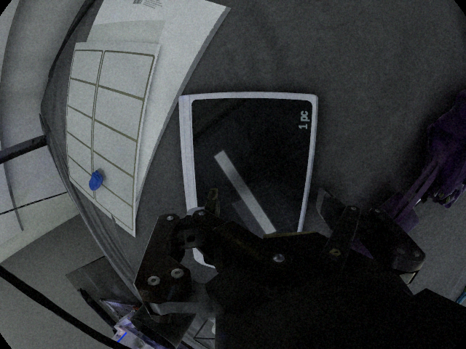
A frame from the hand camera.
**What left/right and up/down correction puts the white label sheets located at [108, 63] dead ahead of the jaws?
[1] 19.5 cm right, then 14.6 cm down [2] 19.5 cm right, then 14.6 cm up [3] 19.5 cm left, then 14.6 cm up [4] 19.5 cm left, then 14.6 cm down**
[3] 19.5 cm left, then 14.6 cm up

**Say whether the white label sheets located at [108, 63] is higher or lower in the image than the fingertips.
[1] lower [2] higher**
[2] higher

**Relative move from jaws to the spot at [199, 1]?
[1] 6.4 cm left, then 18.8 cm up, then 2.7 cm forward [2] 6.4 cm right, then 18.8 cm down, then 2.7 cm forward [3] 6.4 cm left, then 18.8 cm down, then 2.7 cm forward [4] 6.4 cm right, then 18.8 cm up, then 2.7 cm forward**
[1] 6.4 cm left, then 18.8 cm up, then 2.7 cm forward

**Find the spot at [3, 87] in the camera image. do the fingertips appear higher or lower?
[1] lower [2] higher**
[1] lower

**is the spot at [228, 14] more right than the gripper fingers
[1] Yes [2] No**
[2] No

